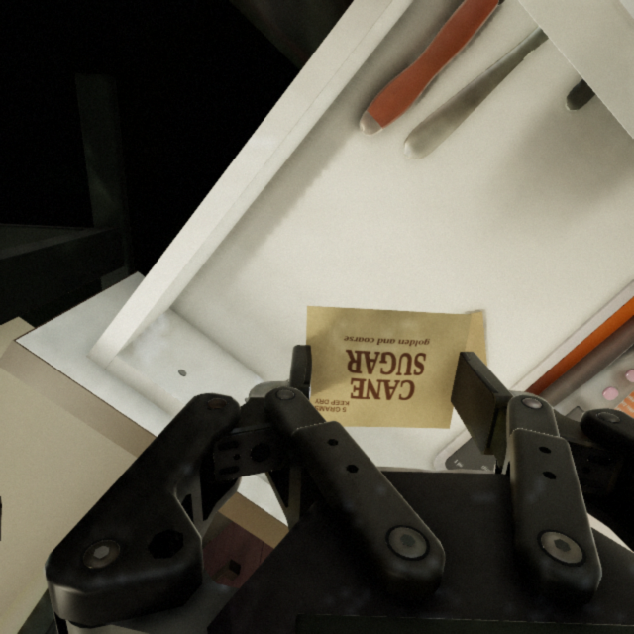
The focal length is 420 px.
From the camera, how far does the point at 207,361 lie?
0.31m

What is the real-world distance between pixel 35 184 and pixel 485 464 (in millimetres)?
1111

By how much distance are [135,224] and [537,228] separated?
942mm

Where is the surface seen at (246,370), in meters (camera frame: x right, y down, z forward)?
(-0.057, 0.043, 0.335)

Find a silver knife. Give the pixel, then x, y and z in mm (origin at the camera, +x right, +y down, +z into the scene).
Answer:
[421,149], at (69, -111, 276)

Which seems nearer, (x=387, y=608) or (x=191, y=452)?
(x=387, y=608)

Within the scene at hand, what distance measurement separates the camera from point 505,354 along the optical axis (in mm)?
329

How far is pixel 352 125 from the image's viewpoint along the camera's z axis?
10.87 inches

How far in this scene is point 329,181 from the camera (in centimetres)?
28.9

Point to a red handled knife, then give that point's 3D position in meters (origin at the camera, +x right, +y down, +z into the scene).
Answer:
(405,86), at (0.055, -0.142, 0.257)

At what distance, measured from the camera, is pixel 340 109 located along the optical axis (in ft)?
0.90

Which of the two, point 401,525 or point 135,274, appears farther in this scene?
point 135,274

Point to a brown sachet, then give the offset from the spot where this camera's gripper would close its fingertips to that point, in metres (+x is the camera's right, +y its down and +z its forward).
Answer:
[403,349], offset (0.007, -0.007, -0.013)

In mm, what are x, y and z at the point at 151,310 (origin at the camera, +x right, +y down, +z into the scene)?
(-93, -4, 234)

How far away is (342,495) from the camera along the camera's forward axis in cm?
7.7

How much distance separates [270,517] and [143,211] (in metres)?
0.92

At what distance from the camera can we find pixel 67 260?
0.74m

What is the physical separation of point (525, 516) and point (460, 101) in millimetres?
263

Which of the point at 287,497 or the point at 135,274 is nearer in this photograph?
the point at 287,497

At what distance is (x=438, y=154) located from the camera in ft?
0.92
